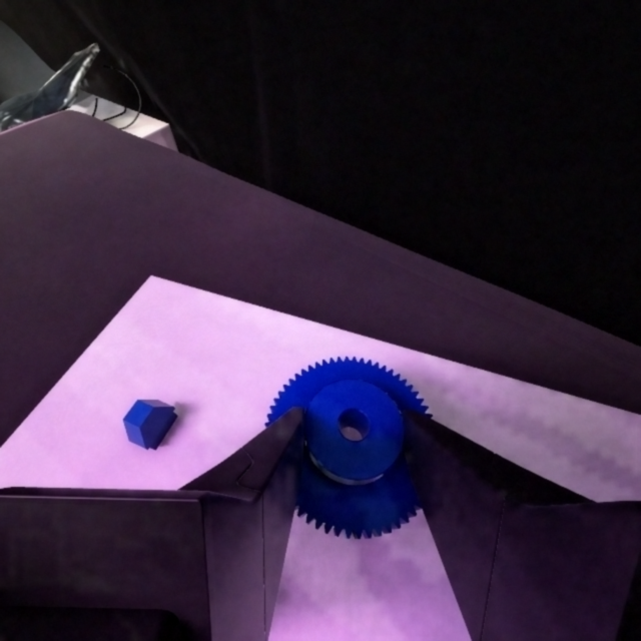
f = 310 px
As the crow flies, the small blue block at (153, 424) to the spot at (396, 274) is 18 centimeters.
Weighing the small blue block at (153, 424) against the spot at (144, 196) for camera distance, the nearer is the small blue block at (153, 424).
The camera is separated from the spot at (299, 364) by 18 centimeters.
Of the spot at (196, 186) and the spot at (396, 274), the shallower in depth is the spot at (396, 274).
